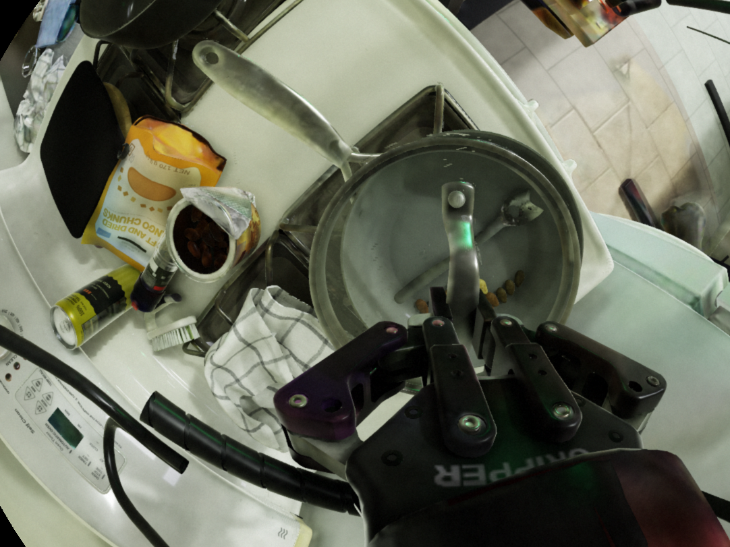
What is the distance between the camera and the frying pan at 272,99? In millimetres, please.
174 millimetres.
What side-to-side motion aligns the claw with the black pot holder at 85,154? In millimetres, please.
Left by 397 millimetres.
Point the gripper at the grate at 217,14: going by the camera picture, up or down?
Up.
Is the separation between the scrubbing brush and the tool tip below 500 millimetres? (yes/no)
Yes.
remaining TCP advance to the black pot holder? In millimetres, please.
110 millimetres.
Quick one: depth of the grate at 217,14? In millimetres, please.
194 millimetres.
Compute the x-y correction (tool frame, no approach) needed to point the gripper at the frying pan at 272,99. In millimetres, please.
Left by 113 millimetres, up by 122 millimetres.
